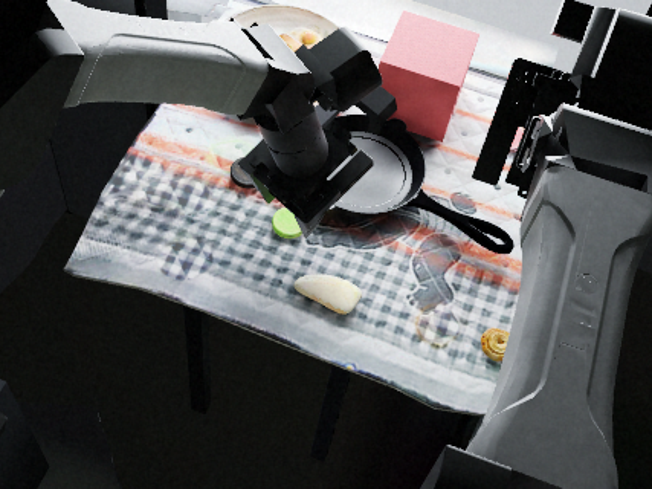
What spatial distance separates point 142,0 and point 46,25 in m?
0.704

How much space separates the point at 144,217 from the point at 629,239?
643 mm

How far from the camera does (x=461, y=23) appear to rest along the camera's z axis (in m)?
1.240

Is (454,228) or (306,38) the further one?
(306,38)

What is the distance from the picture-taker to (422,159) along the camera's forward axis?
3.390ft

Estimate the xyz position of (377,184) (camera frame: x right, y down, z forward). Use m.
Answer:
(0.062, -0.072, 1.026)

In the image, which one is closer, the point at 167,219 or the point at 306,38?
the point at 167,219

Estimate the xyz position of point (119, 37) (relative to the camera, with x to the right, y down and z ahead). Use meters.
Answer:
(-0.145, -0.145, 0.596)

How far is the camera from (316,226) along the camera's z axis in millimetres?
990

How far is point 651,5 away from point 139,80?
2.579ft

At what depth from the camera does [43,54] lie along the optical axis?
53.5cm

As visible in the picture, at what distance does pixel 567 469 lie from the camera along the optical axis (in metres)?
0.369

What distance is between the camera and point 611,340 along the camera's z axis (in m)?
0.411

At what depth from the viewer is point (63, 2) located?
0.586m

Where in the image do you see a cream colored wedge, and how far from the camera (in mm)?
(324, 288), 927 mm

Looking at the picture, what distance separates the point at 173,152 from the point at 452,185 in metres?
0.342

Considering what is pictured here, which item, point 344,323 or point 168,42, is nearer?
point 168,42

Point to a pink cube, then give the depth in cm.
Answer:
(423, 66), 101.1 cm

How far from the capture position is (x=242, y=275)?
943mm
